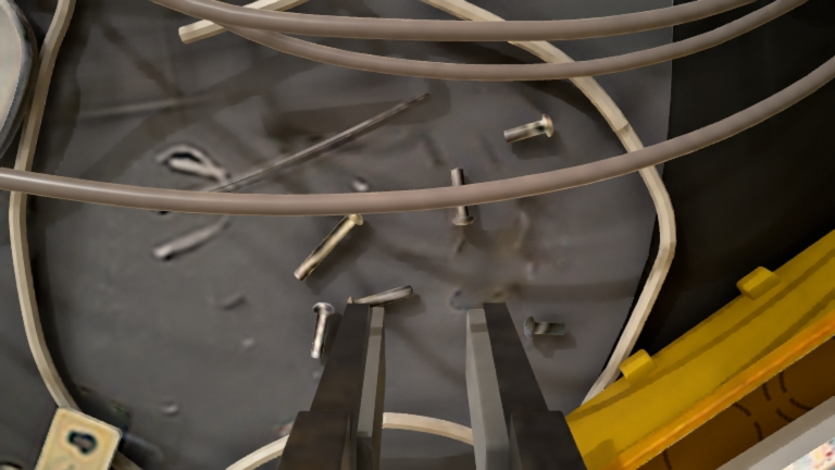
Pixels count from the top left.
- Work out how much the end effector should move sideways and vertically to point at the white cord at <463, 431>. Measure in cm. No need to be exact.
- right 1 cm, then down 5 cm
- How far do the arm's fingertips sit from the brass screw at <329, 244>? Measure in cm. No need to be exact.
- around 6 cm
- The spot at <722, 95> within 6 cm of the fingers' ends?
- no
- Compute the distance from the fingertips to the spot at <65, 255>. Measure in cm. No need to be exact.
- around 12 cm
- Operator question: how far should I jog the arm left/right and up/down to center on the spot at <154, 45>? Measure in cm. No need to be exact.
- left 7 cm, then up 5 cm
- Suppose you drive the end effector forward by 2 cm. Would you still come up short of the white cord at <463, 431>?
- yes
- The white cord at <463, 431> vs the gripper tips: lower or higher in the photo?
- lower
